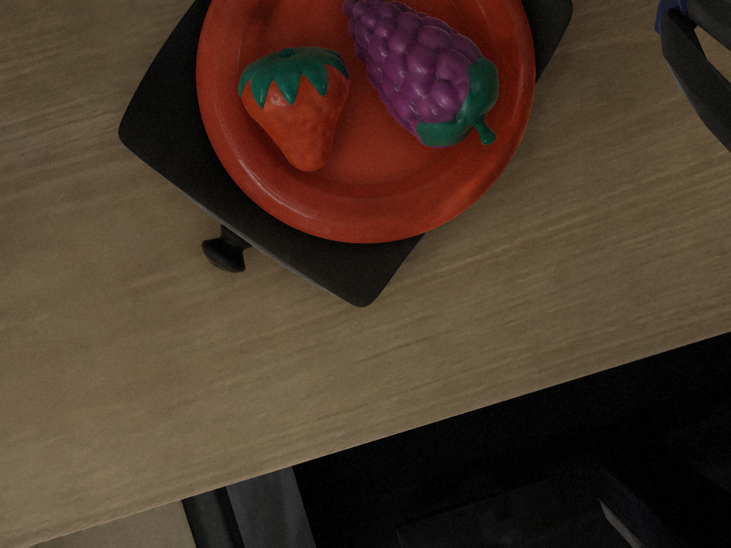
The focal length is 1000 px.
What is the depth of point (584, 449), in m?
1.301
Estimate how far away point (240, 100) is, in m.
0.426
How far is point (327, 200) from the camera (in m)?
0.428
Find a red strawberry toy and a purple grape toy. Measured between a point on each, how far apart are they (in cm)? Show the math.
Red strawberry toy: at (303, 89), depth ≈ 39.2 cm
Purple grape toy: at (449, 100), depth ≈ 39.1 cm
Difference across the image ≈ 5.7 cm
Depth difference = 39.2 - 39.1 = 0.1 cm
Distance = √(difference across the image² + depth difference²) = √(5.7² + 0.1²) = 5.7 cm
